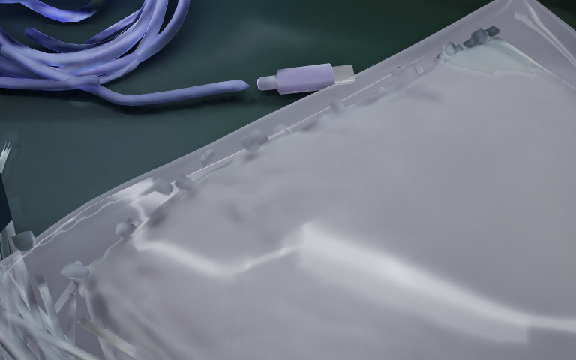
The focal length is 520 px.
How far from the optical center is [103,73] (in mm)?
182

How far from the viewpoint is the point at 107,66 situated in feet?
0.593

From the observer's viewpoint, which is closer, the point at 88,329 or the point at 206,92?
the point at 88,329

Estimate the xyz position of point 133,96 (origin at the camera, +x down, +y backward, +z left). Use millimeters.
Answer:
(-28, -172, 52)

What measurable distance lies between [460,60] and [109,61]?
120 mm

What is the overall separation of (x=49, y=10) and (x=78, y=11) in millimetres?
11

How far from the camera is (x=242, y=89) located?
6.93 inches

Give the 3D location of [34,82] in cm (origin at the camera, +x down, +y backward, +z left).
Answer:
(-3.3, -17.7, 8.7)

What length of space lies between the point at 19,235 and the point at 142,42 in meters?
0.079

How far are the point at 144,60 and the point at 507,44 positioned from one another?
0.414 feet

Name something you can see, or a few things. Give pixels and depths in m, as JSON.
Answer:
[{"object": "coiled purple cable", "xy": [13, 72], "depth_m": 0.179}]

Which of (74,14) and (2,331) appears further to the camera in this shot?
(74,14)

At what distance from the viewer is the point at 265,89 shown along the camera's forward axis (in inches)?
7.01

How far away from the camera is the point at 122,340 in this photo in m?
0.128

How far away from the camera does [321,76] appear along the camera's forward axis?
0.583 ft

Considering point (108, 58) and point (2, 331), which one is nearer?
point (2, 331)

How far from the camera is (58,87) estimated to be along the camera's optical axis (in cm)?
17.6

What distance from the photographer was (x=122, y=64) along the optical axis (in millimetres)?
182
